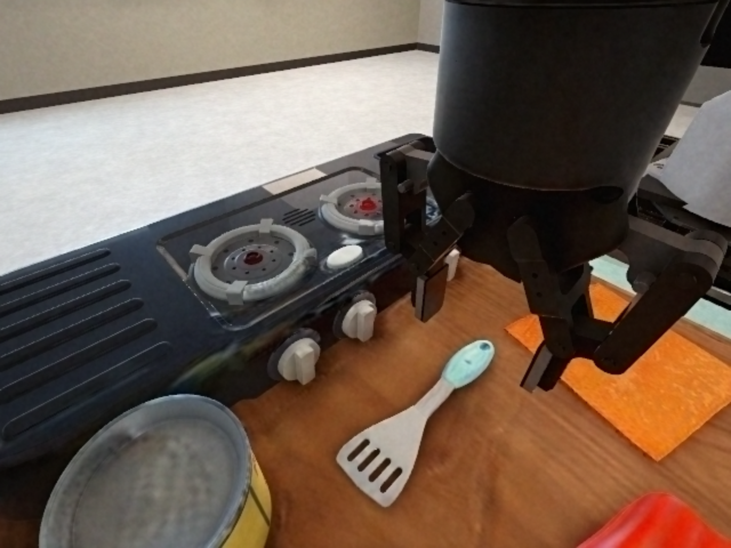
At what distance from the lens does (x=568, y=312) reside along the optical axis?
5.83 inches

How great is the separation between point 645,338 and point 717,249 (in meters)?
0.036

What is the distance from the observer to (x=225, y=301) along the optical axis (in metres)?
0.222

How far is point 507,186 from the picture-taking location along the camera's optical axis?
5.46 inches

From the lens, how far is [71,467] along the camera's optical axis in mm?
132

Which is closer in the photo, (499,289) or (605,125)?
(605,125)

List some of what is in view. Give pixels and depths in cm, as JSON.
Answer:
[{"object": "stove knob", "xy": [355, 319], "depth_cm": 23.6}, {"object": "white stove button", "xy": [344, 254], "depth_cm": 25.7}, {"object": "toy slotted spatula", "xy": [390, 441], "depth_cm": 18.9}]

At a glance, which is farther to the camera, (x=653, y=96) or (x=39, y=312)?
(x=39, y=312)

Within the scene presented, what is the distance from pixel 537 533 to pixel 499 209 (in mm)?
152

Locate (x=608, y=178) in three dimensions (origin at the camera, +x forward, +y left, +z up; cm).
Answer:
(10.5, -7.2, 2.8)

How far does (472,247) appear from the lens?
0.545 feet

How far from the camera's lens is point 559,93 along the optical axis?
0.091 metres

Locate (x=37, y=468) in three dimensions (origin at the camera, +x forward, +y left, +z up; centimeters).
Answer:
(15.1, 13.9, -8.2)

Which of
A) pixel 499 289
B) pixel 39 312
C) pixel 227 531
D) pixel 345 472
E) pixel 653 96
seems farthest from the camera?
pixel 499 289

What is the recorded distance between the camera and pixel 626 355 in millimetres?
136

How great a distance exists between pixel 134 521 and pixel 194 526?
0.022m

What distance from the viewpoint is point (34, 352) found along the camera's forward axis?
7.43 inches

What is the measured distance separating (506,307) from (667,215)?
0.221m
